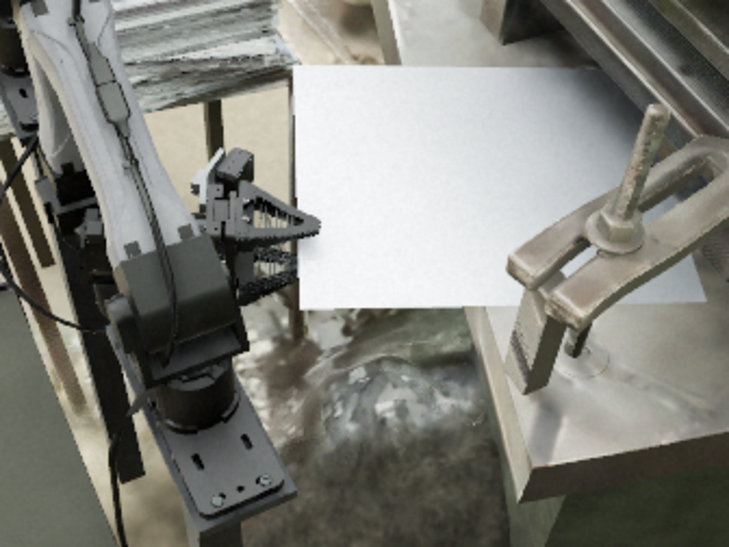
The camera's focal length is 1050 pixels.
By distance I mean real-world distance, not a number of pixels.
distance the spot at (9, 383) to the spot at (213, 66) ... 47.5 cm.
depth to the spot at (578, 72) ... 113.8 cm.
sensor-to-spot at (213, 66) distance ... 137.8 cm.
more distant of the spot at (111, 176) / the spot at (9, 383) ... The spot at (9, 383).
